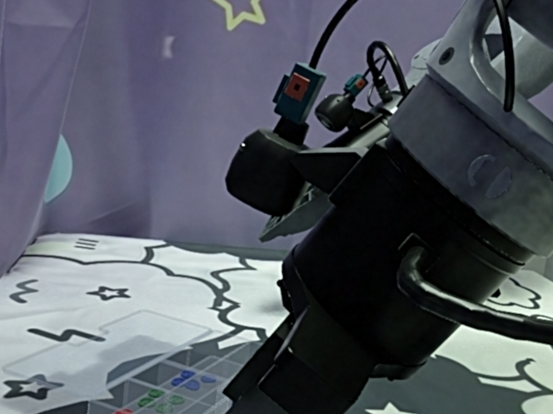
The z-distance from the camera to the spot at (395,272) is 21.7 cm.
Seen from the camera, the clear storage box at (157,379) lies at a depth of 45.7 cm.
By my estimate, the spot at (424,67) is 62.6 cm from the camera.
The distance from the camera to the spot at (288,210) is 25.5 cm.
